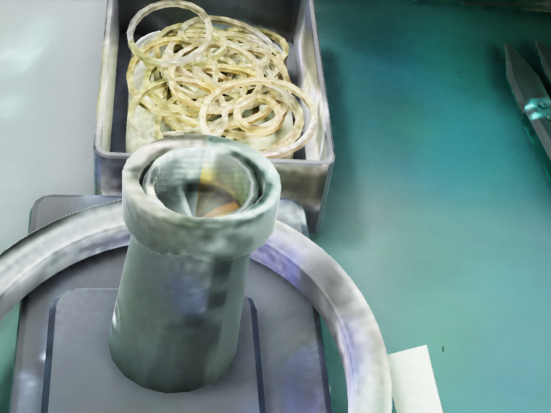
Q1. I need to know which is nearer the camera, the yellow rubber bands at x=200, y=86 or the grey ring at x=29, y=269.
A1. The grey ring.

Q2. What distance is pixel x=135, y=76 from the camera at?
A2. 28.9 cm.

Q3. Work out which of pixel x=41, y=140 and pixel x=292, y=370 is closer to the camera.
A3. Pixel x=292, y=370.

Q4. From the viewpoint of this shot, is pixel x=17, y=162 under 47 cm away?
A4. Yes.

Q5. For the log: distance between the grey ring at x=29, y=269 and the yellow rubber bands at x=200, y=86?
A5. 7.5 cm.

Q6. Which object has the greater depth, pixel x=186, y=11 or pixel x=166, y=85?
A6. Pixel x=186, y=11.

